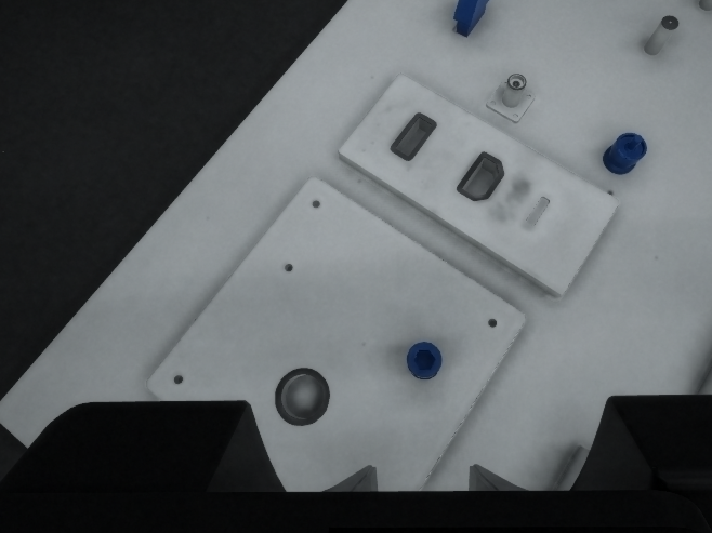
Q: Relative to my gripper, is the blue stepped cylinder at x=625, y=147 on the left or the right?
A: Right.
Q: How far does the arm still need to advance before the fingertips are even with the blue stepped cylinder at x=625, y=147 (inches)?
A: 4.4 inches.
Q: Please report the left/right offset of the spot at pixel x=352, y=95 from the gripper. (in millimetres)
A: Left: 33 millimetres.
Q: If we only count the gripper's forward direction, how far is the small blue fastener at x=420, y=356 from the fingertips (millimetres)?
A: 46 millimetres.
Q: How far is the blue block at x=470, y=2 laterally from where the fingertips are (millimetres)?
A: Right: 23 millimetres.
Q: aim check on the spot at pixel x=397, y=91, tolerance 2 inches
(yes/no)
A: No.
